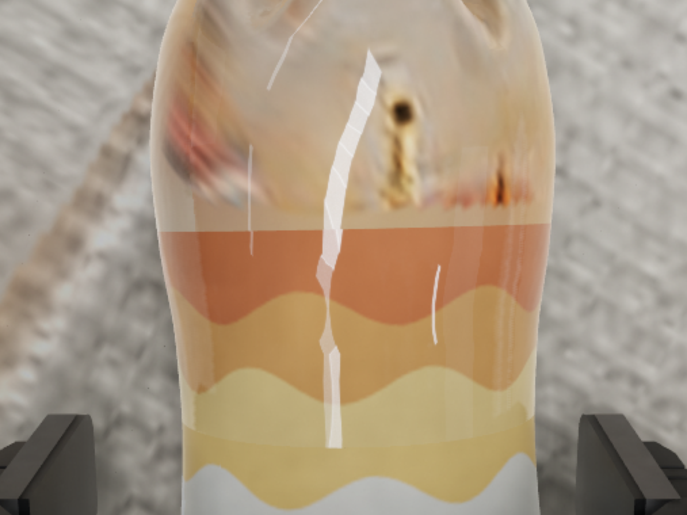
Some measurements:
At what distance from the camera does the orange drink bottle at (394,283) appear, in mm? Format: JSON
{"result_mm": 154}
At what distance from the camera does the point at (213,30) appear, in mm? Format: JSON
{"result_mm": 161}
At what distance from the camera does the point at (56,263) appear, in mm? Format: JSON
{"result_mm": 222}
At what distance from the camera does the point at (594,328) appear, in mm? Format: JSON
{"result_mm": 221}
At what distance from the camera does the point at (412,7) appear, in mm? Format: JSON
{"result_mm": 154}
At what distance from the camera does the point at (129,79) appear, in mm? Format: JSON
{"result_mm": 220}
